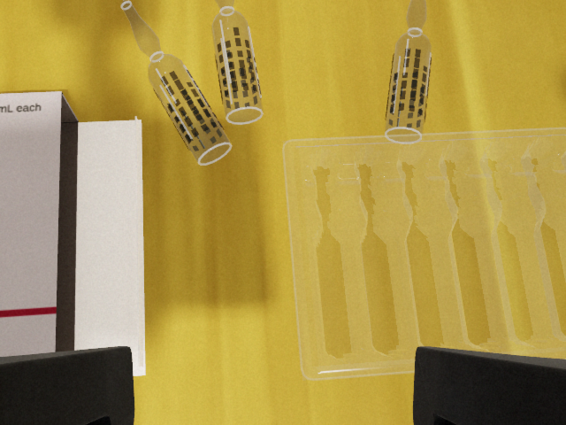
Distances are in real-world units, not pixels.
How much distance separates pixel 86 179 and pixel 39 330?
0.070 m

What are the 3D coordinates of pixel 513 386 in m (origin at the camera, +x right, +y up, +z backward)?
(0.025, -0.019, -0.067)

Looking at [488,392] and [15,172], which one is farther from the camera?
[15,172]

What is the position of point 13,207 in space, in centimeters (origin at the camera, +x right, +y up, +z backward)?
(-9.7, 0.2, -22.5)

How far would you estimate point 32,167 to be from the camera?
0.230 metres

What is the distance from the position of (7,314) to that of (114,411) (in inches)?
5.27

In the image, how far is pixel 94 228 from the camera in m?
0.251

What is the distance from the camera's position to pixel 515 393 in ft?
0.219

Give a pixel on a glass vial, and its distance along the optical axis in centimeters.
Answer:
(402,86), 26.5 centimeters

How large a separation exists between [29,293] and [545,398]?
194 mm

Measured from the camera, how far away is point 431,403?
98 millimetres

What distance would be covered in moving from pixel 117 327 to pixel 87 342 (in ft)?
0.040

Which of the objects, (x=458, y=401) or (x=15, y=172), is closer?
(x=458, y=401)

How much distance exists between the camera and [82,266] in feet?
0.809

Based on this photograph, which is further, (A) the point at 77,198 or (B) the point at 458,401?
(A) the point at 77,198

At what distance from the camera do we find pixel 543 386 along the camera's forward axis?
6.0 cm

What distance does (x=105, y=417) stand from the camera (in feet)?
0.314

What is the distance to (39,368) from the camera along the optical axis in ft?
0.234
